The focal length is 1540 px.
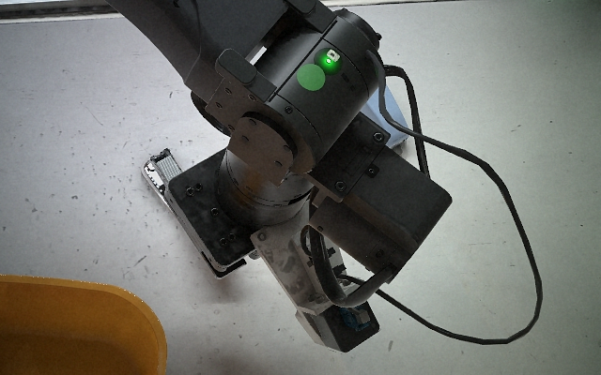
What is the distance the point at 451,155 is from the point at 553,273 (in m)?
0.119

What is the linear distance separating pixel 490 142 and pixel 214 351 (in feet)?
0.885

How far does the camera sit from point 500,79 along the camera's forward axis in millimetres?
1195

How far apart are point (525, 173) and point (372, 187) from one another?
0.344 meters

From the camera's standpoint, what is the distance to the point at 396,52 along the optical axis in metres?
1.198

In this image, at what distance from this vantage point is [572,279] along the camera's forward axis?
112.5cm

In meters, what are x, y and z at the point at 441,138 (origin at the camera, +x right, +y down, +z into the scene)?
(0.107, -0.037, 1.168)

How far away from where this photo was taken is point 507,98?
1.188 meters

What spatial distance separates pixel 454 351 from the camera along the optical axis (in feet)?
3.588

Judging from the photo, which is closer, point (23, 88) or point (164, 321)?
point (164, 321)

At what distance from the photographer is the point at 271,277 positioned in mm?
1107

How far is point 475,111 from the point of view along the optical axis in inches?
46.50

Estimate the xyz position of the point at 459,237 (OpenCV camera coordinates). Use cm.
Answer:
(11.7, 3.7, 113.3)

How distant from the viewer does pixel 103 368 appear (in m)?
1.064

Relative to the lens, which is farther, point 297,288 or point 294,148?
point 297,288

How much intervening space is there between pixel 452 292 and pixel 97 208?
0.870 ft

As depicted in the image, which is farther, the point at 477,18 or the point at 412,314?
the point at 477,18

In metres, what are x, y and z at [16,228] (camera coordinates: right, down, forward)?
(-0.205, 0.029, 1.108)

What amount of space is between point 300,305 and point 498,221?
0.240 metres

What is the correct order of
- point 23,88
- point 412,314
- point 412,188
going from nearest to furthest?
point 412,188, point 412,314, point 23,88

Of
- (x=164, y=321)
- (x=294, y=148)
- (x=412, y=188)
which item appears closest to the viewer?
(x=294, y=148)

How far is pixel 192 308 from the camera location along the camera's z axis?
1.092 meters

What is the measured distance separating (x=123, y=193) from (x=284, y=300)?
0.470 feet
